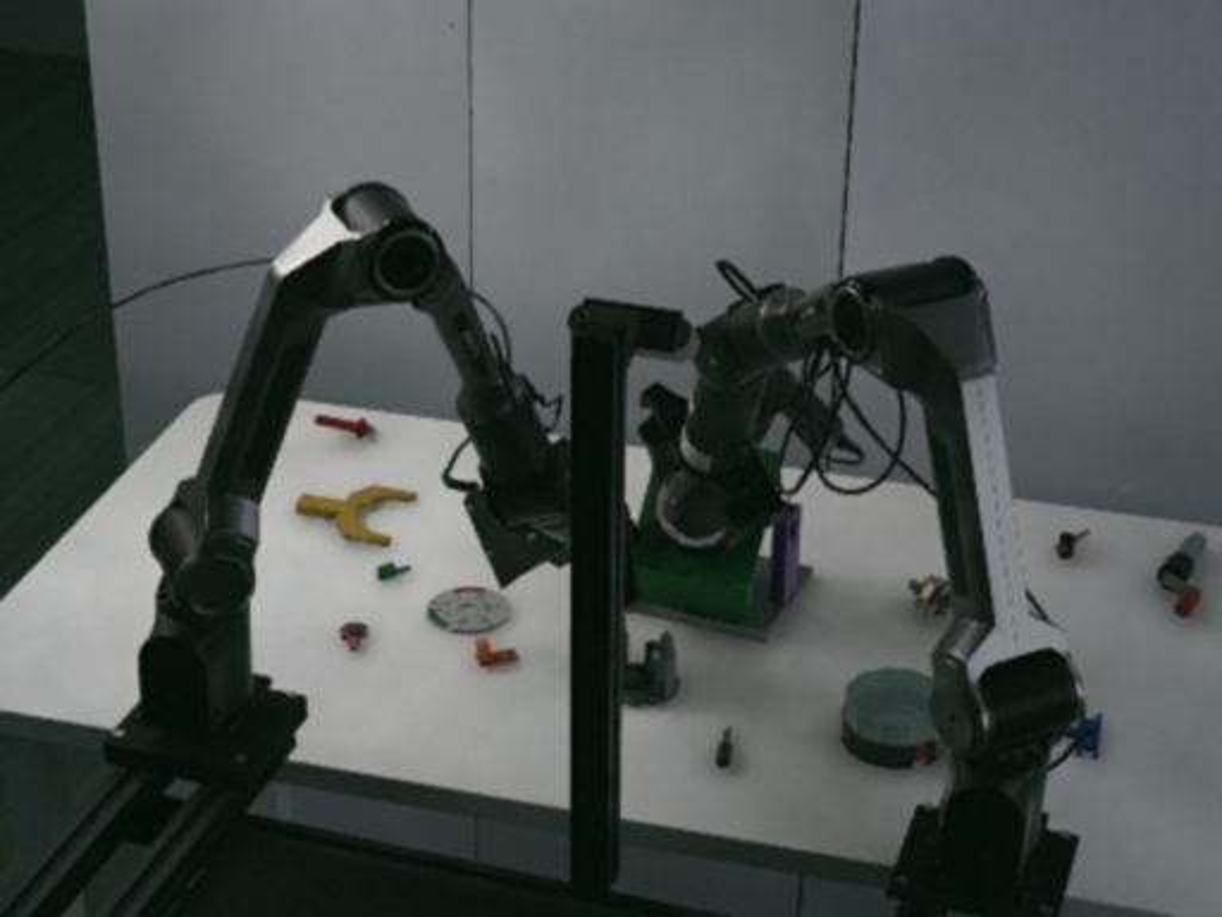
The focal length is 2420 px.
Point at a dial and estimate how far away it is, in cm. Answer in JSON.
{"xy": [490, 619], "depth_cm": 216.1}
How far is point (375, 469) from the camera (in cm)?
241.7
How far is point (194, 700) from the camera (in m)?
1.846
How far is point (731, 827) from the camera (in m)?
1.900
